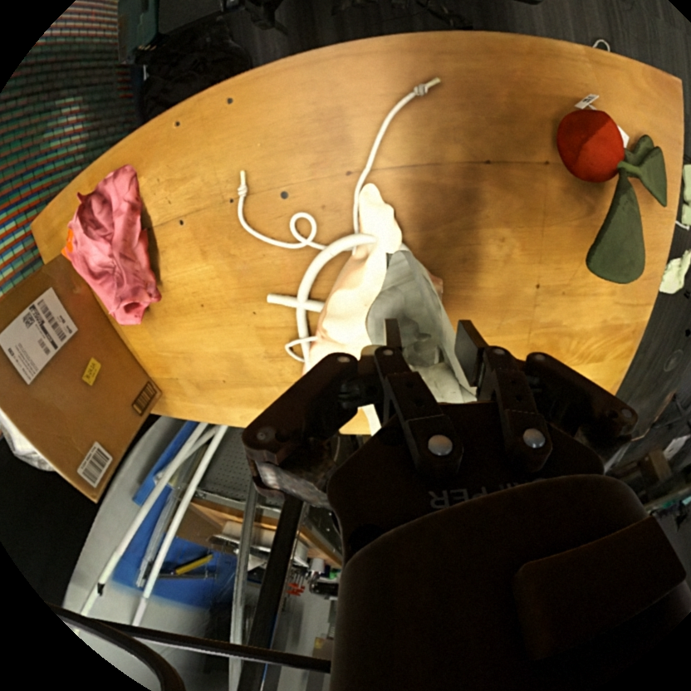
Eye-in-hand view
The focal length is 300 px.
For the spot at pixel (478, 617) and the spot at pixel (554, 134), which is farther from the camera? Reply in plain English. Between the spot at pixel (478, 617) and the spot at pixel (554, 134), the more distant from the lens is the spot at pixel (554, 134).
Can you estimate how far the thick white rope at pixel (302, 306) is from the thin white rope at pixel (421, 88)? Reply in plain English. The direct distance between the thin white rope at pixel (421, 88) and the thick white rope at pixel (302, 306) works out to 284 mm.
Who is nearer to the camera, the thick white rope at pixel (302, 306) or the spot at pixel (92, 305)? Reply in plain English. For the thick white rope at pixel (302, 306) versus the spot at pixel (92, 305), closer to the camera is the thick white rope at pixel (302, 306).
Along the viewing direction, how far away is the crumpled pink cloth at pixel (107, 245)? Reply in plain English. In this image, the depth of the crumpled pink cloth at pixel (107, 245) is roughly 289 mm.
